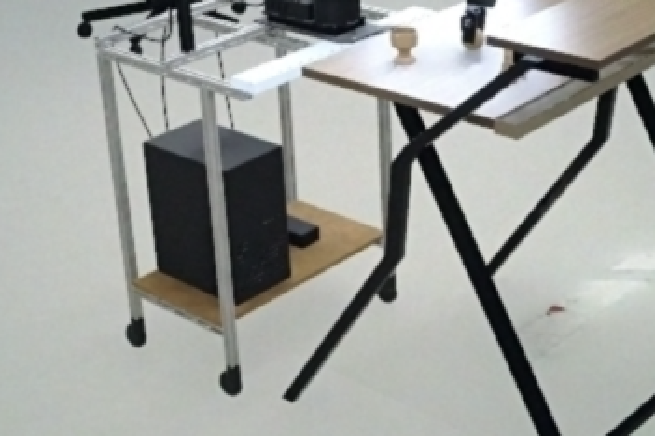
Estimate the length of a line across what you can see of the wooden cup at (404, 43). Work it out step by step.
Real size ≈ 7.1 cm
Edge pixels: (404, 26), (404, 65)
Size in the image = 65 - 26 = 39 px
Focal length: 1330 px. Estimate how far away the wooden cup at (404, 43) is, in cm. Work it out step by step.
Distance = focal length × real size / size in the image = 1330 × 7.1 / 39 = 242.1 cm
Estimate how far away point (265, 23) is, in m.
2.58
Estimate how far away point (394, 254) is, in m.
2.29
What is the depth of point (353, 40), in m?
2.46
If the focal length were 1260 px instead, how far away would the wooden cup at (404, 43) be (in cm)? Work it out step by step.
Distance = focal length × real size / size in the image = 1260 × 7.1 / 39 = 229.4 cm
